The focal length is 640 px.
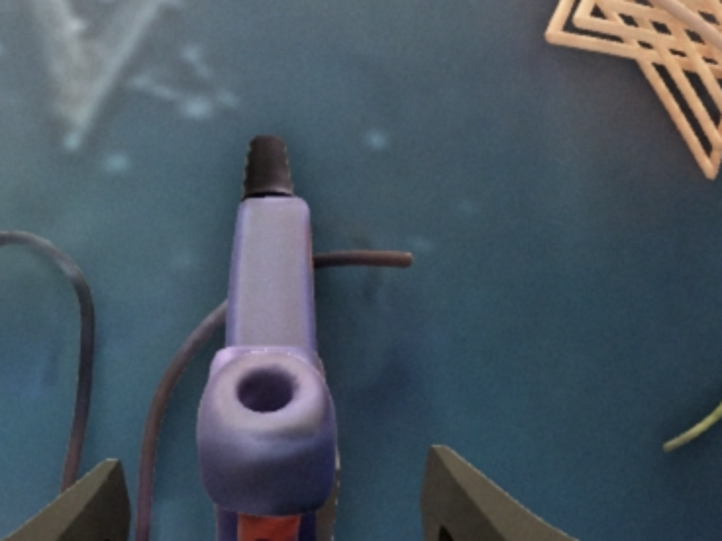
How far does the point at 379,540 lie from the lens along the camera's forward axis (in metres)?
0.177

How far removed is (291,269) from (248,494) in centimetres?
7.1

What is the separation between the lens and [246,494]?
87 mm

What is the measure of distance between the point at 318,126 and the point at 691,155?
136 mm

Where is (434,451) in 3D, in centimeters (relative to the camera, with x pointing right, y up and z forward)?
(1.3, -3.1, 10.6)

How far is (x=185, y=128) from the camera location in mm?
192

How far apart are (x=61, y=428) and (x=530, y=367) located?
0.471ft

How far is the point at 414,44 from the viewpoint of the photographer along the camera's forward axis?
0.207 meters

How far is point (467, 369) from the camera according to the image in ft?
0.620

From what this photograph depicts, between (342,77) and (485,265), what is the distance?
75 mm

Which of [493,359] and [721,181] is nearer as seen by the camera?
[493,359]

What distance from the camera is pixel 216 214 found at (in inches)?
7.41

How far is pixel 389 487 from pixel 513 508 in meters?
0.103

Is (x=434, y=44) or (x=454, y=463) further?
(x=434, y=44)

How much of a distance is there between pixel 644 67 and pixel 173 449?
0.207 meters

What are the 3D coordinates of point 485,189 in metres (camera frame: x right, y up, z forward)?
(0.040, 0.026, 0.200)

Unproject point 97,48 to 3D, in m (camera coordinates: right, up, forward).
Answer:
(-0.087, 0.077, 0.194)

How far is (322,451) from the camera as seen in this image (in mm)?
89

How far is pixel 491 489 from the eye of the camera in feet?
0.292

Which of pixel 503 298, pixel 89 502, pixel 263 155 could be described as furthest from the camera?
pixel 503 298

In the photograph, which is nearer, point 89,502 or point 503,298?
point 89,502

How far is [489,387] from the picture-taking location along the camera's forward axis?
18.9cm

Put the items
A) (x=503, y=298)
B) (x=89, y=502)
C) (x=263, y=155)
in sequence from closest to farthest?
(x=89, y=502) < (x=263, y=155) < (x=503, y=298)
